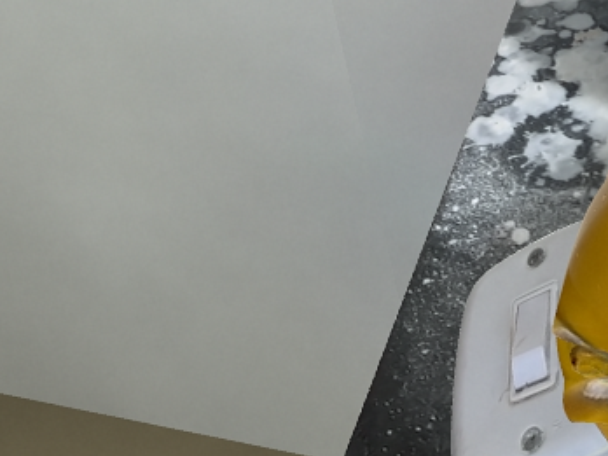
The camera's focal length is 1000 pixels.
Could you work out the distance between the rocker switch at <526, 322> and the surface at <60, 158>?
A) 358.9 centimetres
B) 86.6 centimetres
C) 730.7 centimetres
D) 176.3 centimetres
B
Can you tell how far the rocker switch at <526, 322> is from the camera?
A) 9.0 centimetres
B) 27.3 centimetres
C) 15.6 centimetres
D) 47.6 centimetres
B
Checking: how far is the surface at <34, 147> from my camera right now?
A) 13.7 centimetres
B) 27.2 centimetres
C) 107.5 centimetres
D) 54.1 centimetres
C
Please identify which of the surface at <257, 69> and the surface at <60, 158> is nearest the camera.
A) the surface at <257, 69>
B) the surface at <60, 158>
A
How far does the surface at <268, 421> lie from the point of view of this shot?
A) 285.1 centimetres
B) 133.1 centimetres
B
